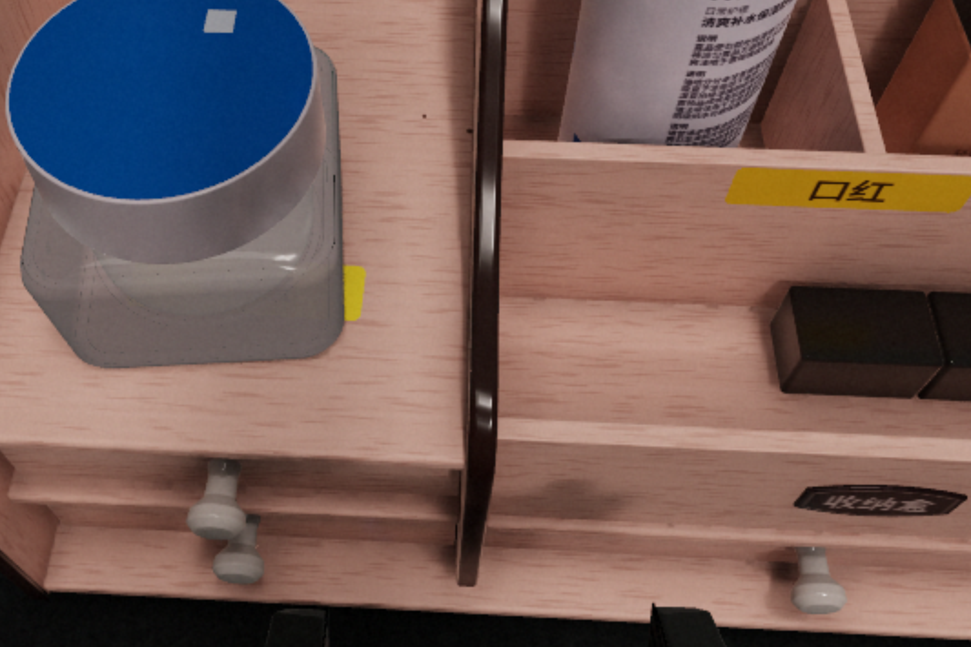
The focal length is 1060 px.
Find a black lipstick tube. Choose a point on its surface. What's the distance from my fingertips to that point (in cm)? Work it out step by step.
Where the fingertips would meet: pixel (488, 645), depth ≈ 16.9 cm
Black lipstick tube: pixel (917, 332), depth ≈ 24.1 cm
Forward = object depth − fingertip depth = 24.1 − 16.9 = 7.2 cm
Right of the fingertips ≈ 10.3 cm
Down from the fingertips ≈ -3.9 cm
Total distance = √(forward² + right² + down²) = √(7.2² + 10.3² + (-3.9)²) = 13.2 cm
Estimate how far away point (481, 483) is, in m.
0.204
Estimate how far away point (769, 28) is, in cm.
21.0
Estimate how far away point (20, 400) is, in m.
0.211
